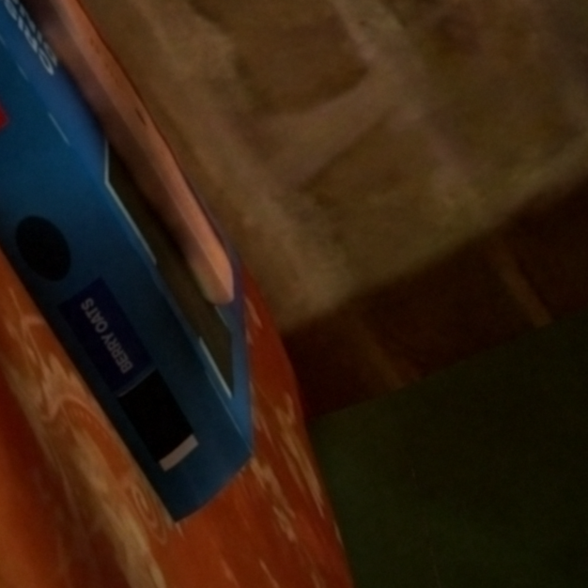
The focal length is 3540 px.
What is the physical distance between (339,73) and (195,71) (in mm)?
55

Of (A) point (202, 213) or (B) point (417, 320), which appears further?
(B) point (417, 320)

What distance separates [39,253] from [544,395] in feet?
1.064

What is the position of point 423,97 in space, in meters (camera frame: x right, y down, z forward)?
(0.049, -0.075, 1.353)

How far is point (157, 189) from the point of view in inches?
41.92

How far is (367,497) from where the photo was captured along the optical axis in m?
1.308

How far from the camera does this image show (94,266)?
3.355ft

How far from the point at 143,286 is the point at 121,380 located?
28 mm

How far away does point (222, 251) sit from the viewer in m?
1.098

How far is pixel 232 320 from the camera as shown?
1120mm

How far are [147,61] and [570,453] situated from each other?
0.704 feet

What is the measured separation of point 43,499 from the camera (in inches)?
36.59

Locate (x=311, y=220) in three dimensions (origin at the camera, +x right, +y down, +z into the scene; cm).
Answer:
(0.7, -2.9, 137.8)

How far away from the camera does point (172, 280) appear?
1.054 meters

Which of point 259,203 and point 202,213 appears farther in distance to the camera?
point 259,203

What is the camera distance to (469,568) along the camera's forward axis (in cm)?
127.8
